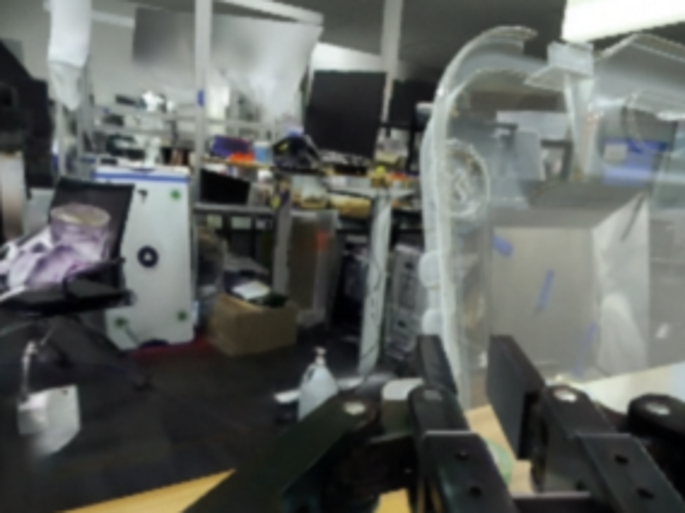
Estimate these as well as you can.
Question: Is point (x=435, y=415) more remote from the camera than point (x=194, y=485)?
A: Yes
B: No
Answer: B

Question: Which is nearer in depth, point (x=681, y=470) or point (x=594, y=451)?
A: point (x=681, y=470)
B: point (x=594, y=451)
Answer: B

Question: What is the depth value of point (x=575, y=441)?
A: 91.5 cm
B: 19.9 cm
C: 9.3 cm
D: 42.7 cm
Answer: C

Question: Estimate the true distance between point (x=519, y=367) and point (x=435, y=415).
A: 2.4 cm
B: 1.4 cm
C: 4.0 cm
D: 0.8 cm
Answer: C

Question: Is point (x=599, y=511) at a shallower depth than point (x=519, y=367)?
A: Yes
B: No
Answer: A

